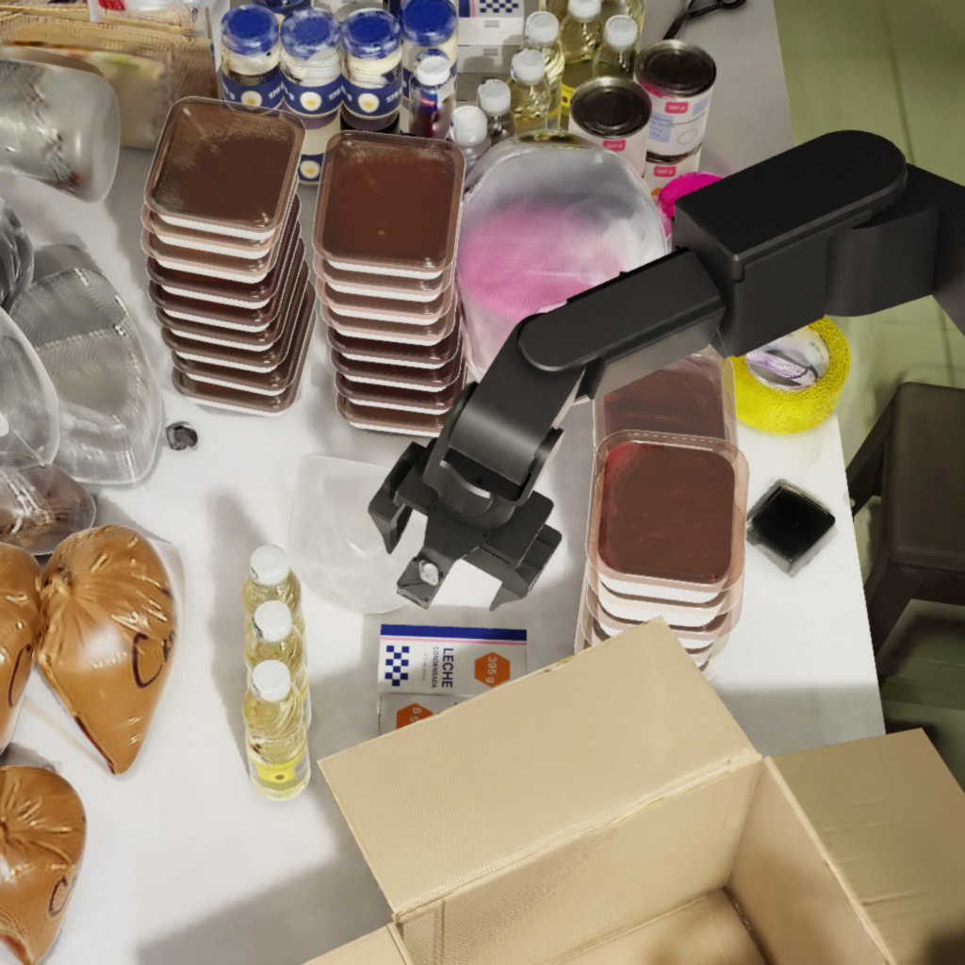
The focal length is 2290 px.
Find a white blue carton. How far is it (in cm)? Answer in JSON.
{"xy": [471, 666], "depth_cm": 180.6}
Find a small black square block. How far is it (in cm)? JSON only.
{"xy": [783, 543], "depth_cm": 194.3}
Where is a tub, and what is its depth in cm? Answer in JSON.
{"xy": [364, 212], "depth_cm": 185.0}
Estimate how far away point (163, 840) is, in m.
1.802
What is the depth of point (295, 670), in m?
1.758
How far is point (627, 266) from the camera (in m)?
1.933
